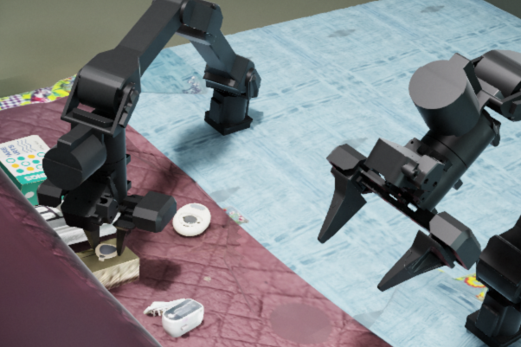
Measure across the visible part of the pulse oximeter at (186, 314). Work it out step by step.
Real span ≈ 6.2 cm
Endpoints: (163, 328), (203, 305)
Span in the image = √((203 − 163)² + (328 − 305)²) = 46 px
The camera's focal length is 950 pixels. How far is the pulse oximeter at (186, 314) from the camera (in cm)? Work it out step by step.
Depth = focal length × real span ÷ span in the image = 950 × 6.2 ÷ 46 = 128.0 cm
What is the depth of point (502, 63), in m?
0.99
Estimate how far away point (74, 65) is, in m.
2.92
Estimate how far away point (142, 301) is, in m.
1.31
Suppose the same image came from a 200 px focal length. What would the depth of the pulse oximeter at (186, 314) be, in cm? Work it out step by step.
Depth = focal length × real span ÷ span in the image = 200 × 6.2 ÷ 46 = 27.0 cm
